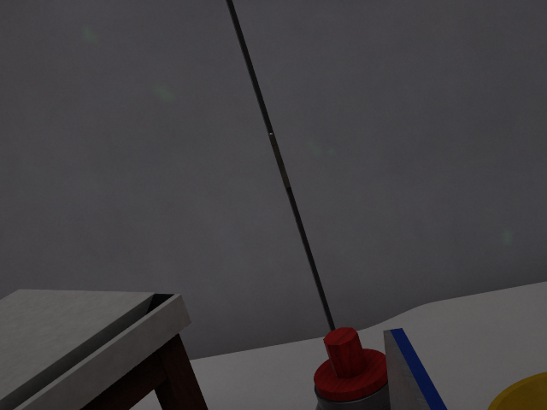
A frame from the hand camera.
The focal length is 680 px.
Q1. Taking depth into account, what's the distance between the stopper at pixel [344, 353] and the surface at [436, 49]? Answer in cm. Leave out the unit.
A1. 24.0

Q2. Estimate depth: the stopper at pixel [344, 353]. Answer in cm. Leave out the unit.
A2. 32.7

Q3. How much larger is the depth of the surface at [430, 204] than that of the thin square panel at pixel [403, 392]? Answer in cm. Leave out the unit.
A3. 28.2

